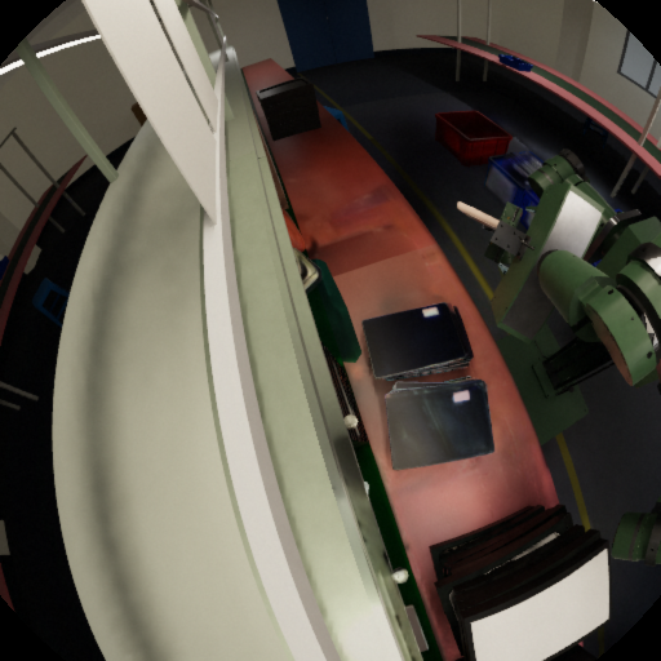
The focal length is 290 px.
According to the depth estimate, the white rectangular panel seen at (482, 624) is 237 millimetres from the camera.
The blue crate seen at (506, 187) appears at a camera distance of 1673 millimetres.
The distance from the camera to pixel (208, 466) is 327 millimetres.
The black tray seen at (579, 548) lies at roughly 268 millimetres from the camera.
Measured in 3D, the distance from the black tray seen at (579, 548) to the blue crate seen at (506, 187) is 2164 millimetres.
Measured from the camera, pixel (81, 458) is 355 millimetres away.
